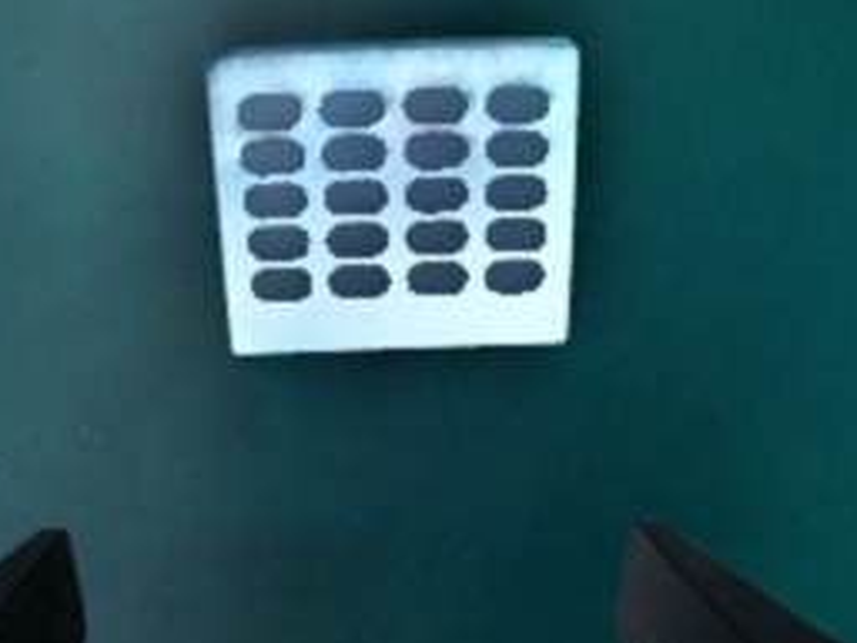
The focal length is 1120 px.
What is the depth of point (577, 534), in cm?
17.1
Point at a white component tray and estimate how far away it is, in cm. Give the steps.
Position in the image: (323, 226)
Edges: (218, 200), (575, 187)
Span in the image = sqrt((575 - 218)**2 + (200 - 187)**2) = 357 px
Real span ~ 4.4 cm
Distance = focal length * real span / span in the image = 1120 * 4.4 / 357 = 13.8 cm
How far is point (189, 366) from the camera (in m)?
0.16
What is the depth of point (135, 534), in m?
0.17
